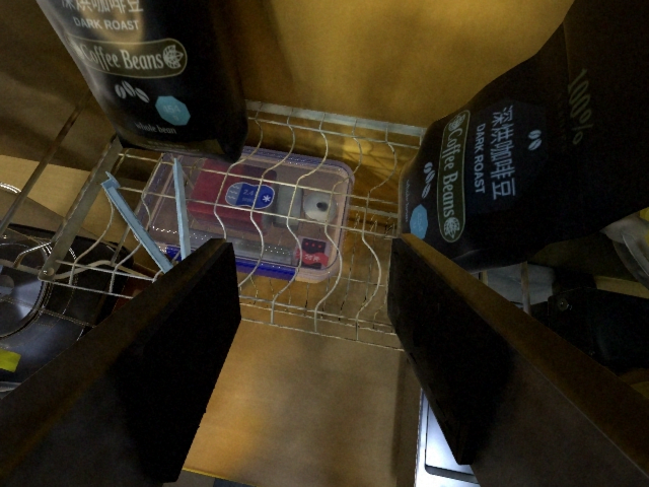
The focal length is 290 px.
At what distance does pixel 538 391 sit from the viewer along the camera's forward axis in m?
0.031

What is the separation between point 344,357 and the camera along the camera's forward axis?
502mm

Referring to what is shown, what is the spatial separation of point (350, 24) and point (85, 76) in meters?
0.225

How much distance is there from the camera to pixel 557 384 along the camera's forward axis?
2.9 centimetres

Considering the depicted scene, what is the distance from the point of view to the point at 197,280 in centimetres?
5.3

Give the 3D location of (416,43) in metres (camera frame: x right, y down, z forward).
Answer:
(0.077, -0.169, 0.242)

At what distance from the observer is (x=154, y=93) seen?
23.1cm

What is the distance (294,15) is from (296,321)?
1.423 ft

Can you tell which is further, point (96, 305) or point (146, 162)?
point (146, 162)

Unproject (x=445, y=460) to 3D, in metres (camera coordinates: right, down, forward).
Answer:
(0.161, 0.288, 0.384)

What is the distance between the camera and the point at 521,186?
0.491 feet

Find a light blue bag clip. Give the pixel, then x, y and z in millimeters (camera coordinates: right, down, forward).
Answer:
[142, 235], at (-163, -7, 258)

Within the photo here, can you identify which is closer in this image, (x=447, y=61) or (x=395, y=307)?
(x=395, y=307)

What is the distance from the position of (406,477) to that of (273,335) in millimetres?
282

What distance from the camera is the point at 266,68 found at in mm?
294

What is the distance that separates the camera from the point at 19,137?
20.94 inches

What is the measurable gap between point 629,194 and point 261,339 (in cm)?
50.1

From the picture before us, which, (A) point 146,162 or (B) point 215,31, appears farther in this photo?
(A) point 146,162
